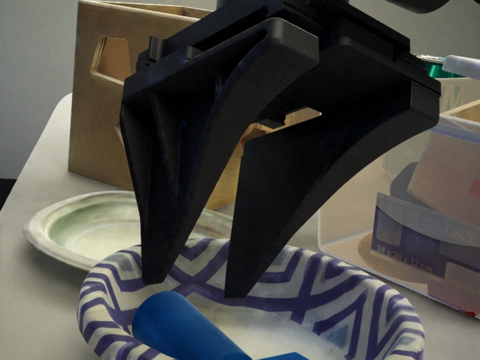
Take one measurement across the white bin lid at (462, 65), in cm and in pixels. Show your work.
True size: about 1.5 cm
Endpoints: (460, 75), (465, 57)
Size in the image = sqrt((465 - 460)^2 + (75 - 57)^2) = 19 px
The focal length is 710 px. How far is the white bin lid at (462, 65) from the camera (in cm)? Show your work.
Depth = focal length * true size / size in the image = 710 * 1.5 / 19 = 56.1 cm
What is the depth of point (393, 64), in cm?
26.6
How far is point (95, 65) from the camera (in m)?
0.567
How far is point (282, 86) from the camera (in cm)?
25.2
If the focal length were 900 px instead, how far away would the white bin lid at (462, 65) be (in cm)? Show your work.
Depth = focal length * true size / size in the image = 900 * 1.5 / 19 = 71.1 cm
